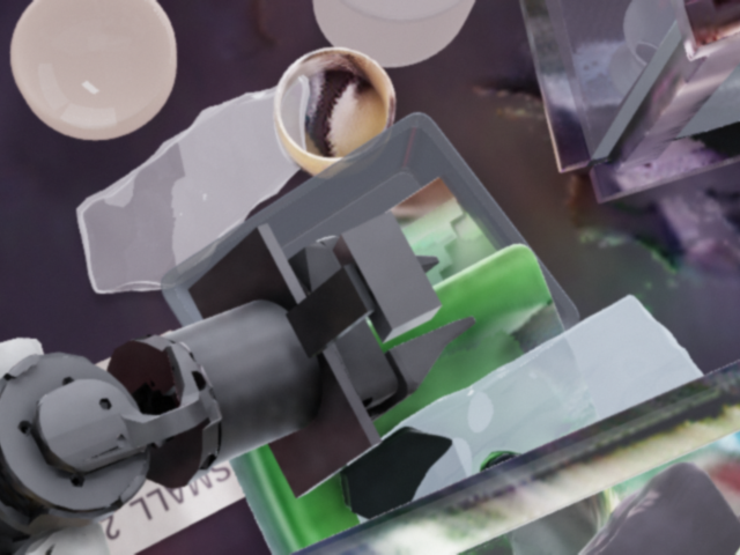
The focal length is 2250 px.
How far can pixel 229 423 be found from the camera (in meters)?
0.890

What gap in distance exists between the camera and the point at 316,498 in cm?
107.7

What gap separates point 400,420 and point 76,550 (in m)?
0.265

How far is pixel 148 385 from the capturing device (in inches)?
35.73

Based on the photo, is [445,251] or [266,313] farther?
[445,251]

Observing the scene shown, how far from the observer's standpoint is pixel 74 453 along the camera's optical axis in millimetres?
831

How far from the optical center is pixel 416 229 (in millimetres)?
1124

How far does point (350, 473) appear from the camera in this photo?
3.488 ft

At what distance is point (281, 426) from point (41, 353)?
0.106 metres

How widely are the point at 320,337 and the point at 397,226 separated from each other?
5.7cm

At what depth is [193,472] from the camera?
0.889 meters

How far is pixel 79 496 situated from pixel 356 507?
266 millimetres

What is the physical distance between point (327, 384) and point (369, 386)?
17 mm

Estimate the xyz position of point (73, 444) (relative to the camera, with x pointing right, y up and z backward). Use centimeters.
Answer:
(-11.0, -6.2, -83.1)

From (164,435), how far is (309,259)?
11.9 centimetres

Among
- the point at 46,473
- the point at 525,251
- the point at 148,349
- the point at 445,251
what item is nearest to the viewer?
the point at 46,473

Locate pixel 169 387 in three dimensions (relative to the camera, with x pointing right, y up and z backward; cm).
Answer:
(-7.9, -4.3, -88.5)

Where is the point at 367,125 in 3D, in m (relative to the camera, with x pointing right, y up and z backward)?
(-0.001, 0.079, -1.162)

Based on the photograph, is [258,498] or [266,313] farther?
[258,498]

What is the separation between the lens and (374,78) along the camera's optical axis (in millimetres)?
1151

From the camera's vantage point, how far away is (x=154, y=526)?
1122mm

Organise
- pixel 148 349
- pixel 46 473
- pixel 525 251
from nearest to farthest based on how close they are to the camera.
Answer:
pixel 46 473 → pixel 148 349 → pixel 525 251

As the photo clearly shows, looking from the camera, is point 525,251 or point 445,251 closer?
point 525,251
